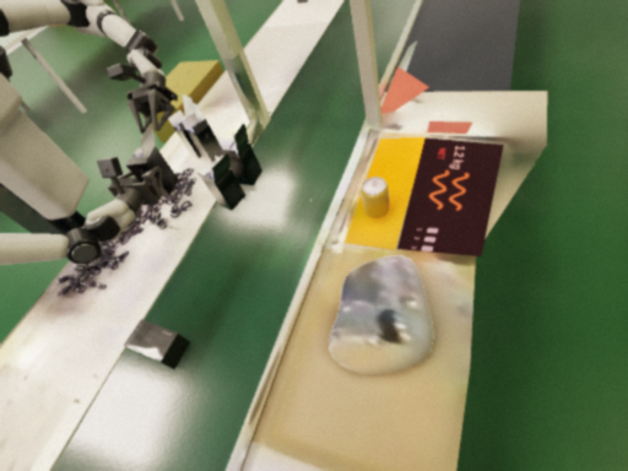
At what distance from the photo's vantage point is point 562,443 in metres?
1.16

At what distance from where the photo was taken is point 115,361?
0.85m

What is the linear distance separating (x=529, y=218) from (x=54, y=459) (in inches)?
74.08

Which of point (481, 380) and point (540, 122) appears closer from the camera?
point (540, 122)

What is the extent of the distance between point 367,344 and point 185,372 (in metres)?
0.42

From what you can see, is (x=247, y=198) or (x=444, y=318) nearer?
(x=444, y=318)

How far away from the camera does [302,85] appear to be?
141.4cm

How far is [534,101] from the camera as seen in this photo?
1.05 metres

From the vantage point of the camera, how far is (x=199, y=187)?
1.18m

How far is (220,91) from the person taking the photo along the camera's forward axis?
152.9 centimetres

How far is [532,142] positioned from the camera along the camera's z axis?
954 millimetres

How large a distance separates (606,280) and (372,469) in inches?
53.72

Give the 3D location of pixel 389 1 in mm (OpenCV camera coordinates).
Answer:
(351, -1087, 1671)

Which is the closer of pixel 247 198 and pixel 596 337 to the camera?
pixel 247 198

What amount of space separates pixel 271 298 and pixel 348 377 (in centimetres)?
26.4

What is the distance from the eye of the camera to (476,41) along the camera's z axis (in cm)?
130.6

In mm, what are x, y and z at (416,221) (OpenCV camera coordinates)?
(253, -35, 886)
